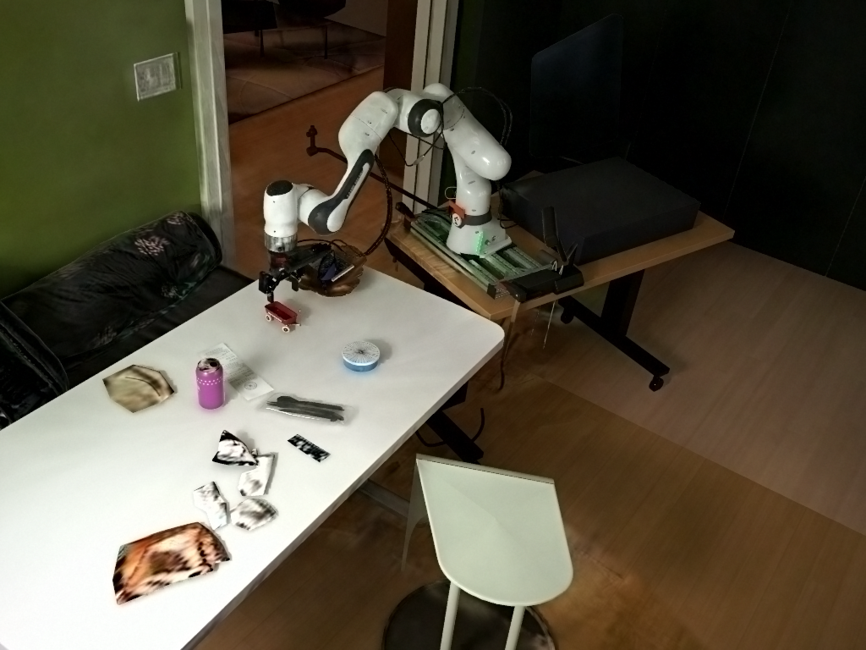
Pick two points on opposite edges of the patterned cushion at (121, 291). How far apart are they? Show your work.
Real span ~ 28.1 cm
Edges: (96, 246), (137, 319)
Span in pixels = sqrt((137 - 96)**2 + (319 - 246)**2) = 84 px
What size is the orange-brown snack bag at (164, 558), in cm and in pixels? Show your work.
Real span ~ 21.8 cm
Edges: (112, 577), (218, 539)
Span in pixels = sqrt((218 - 112)**2 + (577 - 539)**2) = 113 px
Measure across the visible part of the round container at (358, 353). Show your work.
Real span ~ 10.4 cm
Edges: (341, 353), (379, 353)
Span in pixels = 379 - 341 = 38 px
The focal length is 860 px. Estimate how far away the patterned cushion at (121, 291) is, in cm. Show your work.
Depth = focal length * real span / span in pixels = 860 * 28.1 / 84 = 287.7 cm
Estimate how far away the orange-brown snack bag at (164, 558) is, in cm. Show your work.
Depth = focal length * real span / span in pixels = 860 * 21.8 / 113 = 165.9 cm
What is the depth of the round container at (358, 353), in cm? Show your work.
Depth = focal length * real span / span in pixels = 860 * 10.4 / 38 = 235.4 cm
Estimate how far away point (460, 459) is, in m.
3.168
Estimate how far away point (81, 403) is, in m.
2.148
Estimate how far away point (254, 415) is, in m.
2.171
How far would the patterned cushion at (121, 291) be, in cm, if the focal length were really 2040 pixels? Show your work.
Depth = focal length * real span / span in pixels = 2040 * 28.1 / 84 = 682.4 cm
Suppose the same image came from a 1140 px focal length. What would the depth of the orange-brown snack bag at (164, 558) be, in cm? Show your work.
Depth = focal length * real span / span in pixels = 1140 * 21.8 / 113 = 219.9 cm
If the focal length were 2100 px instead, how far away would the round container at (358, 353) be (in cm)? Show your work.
Depth = focal length * real span / span in pixels = 2100 * 10.4 / 38 = 574.7 cm
